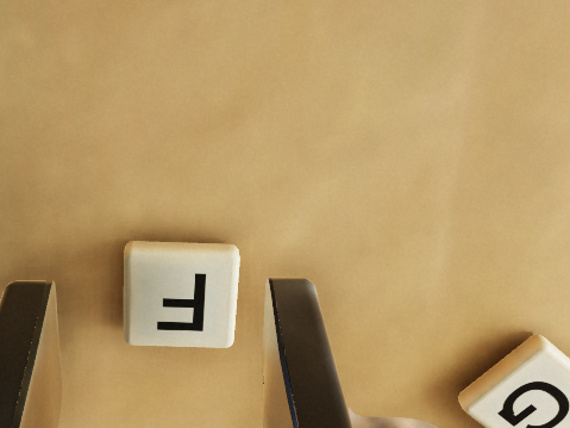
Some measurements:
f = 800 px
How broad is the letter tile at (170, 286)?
Approximately 18 mm.
